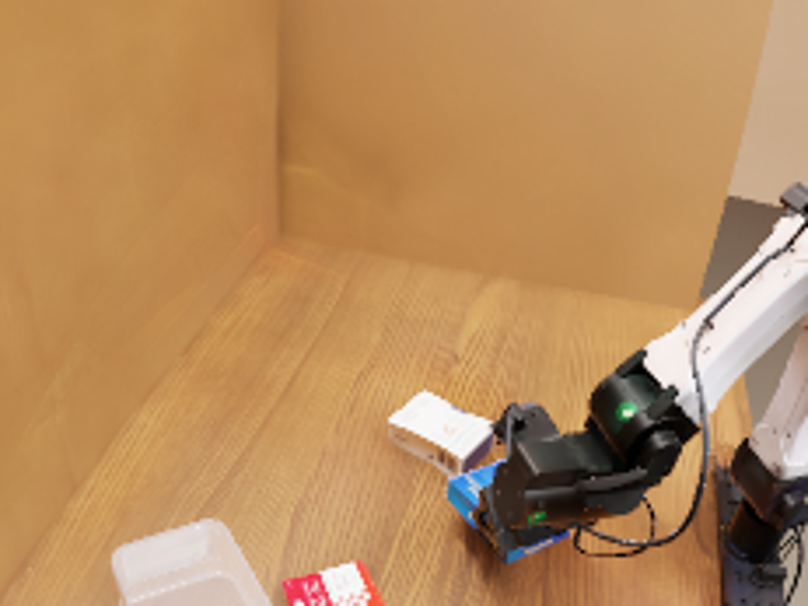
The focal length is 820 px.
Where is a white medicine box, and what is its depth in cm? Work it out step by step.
Position in the image: (431, 436)
Endpoints: (399, 413), (485, 457)
Size in pixels = sqrt((485 - 399)**2 + (457 - 413)**2) = 97 px
Physical size ~ 11.8 cm
Distance from the camera = focal length * physical size / size in pixels = 820 * 11.8 / 97 = 99.8 cm
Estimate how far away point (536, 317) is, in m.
1.278
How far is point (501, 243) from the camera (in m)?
1.340
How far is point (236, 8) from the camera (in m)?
1.062
